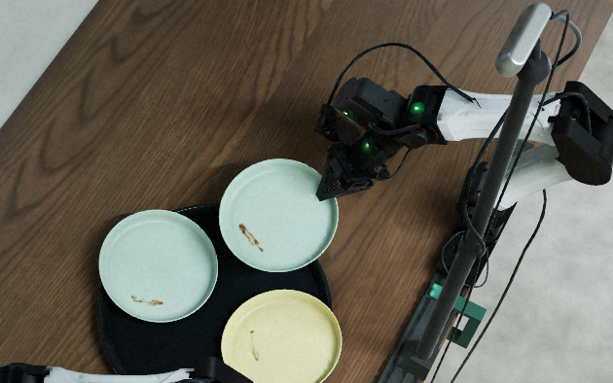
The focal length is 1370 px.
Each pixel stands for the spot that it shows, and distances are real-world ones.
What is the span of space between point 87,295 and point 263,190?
1.044 ft

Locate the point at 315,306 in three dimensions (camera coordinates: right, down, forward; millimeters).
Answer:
(15, 181, 2142)

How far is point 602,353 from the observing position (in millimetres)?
2984

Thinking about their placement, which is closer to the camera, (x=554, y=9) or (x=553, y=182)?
(x=553, y=182)

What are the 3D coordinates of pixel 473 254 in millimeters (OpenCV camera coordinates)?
(213, 80, 1740)

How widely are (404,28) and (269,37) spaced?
9.58 inches

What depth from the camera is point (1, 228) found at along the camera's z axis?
218.3cm

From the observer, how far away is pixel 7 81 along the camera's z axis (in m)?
2.199

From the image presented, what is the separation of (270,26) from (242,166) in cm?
28.6

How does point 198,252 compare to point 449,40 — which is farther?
point 449,40

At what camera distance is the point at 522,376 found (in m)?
2.942

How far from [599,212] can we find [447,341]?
503 mm

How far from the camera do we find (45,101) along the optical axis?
7.538ft

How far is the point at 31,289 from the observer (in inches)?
84.28

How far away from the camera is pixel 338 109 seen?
2.003m

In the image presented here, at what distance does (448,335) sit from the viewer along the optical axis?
2260 mm

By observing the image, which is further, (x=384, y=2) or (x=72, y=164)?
(x=384, y=2)
